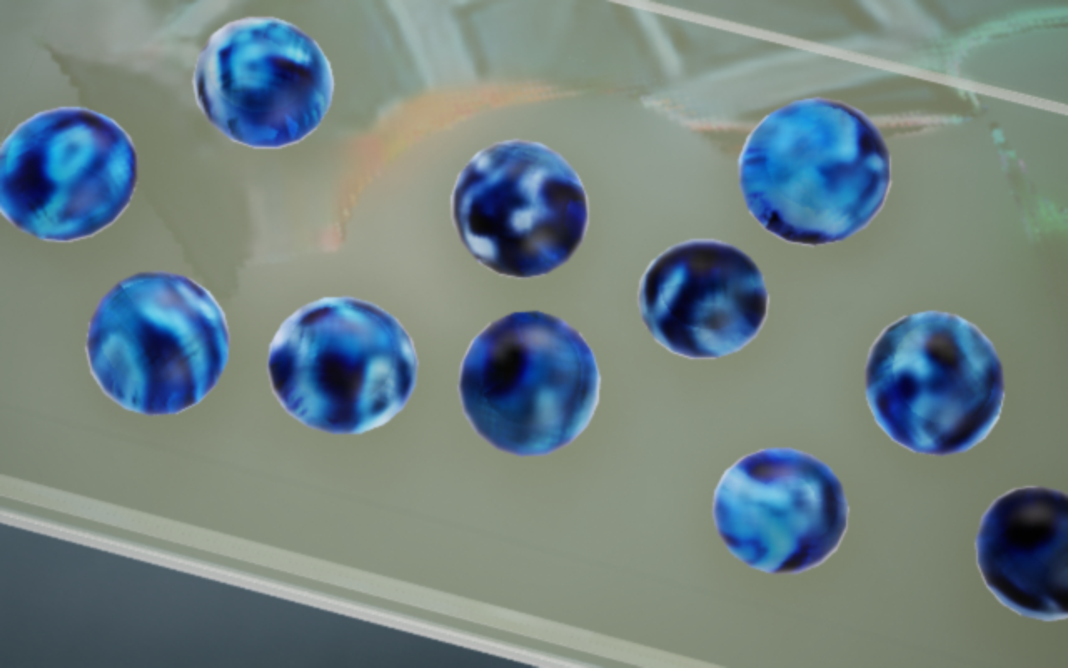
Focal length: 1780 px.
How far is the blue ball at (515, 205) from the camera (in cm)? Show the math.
Real span ≈ 2.8 cm
Opposite edges: (473, 157), (566, 262)
Span in the image = sqrt((566 - 473)^2 + (262 - 157)^2) = 140 px
Depth = focal length * real span / span in the image = 1780 * 2.8 / 140 = 35.6 cm
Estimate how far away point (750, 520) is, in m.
0.33
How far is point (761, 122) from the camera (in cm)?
36.4
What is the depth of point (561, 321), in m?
0.35
